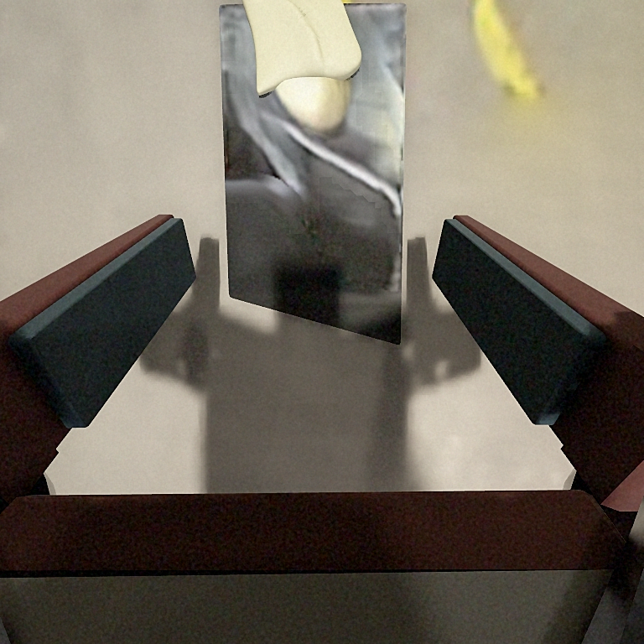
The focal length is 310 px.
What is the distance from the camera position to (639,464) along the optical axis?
0.040 metres

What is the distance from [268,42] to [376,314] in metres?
0.111

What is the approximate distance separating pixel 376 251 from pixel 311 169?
42 mm

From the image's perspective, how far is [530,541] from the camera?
0.86 inches

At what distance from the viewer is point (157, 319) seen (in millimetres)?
77

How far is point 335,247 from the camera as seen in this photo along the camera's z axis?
12.9cm

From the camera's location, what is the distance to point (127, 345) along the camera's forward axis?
0.065 meters

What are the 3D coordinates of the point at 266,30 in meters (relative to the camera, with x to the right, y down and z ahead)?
(-0.021, -0.108, 0.117)

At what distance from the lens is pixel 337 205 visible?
0.128 m

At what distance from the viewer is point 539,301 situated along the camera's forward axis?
0.174ft

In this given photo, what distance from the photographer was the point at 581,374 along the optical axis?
4.8cm

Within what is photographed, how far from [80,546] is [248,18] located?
16.3cm

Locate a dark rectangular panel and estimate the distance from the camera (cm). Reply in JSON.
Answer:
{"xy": [299, 217], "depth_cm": 12.8}

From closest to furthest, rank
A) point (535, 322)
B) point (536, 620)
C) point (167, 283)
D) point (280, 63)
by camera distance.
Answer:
1. point (536, 620)
2. point (535, 322)
3. point (167, 283)
4. point (280, 63)

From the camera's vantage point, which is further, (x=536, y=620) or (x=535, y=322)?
(x=535, y=322)

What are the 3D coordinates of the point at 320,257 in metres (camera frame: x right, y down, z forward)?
(-0.001, -0.026, 0.129)

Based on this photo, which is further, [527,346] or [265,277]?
[265,277]

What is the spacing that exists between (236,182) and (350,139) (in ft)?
0.160
